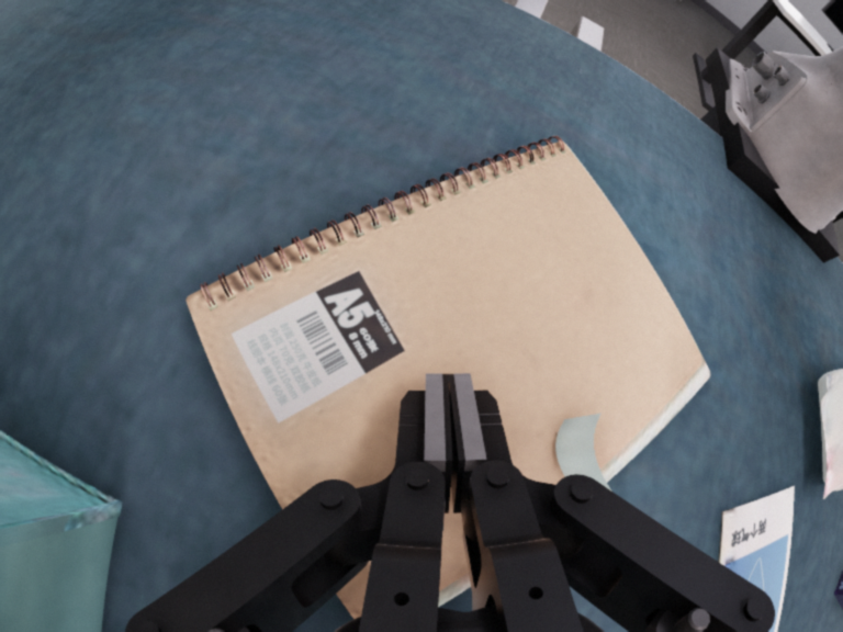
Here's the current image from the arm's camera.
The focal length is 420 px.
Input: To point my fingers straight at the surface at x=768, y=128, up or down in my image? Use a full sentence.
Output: In my own camera frame, to point at the surface at x=768, y=128 I have to go up.
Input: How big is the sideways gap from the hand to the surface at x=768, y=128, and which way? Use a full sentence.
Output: The left-right offset of the surface at x=768, y=128 with respect to the end effector is 11.4 inches right.
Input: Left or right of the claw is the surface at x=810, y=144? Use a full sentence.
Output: Compared with the jaws, the surface at x=810, y=144 is off to the right.
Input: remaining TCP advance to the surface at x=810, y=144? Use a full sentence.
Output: The forward distance from the fingertips along the gripper's axis to the surface at x=810, y=144 is 6.3 inches.
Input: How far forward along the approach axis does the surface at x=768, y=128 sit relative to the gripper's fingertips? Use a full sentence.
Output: The gripper's remaining advance to be level with the surface at x=768, y=128 is 7.6 inches.
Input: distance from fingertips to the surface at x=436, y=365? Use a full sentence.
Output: The surface at x=436, y=365 sits 1.5 inches from the gripper's fingertips.
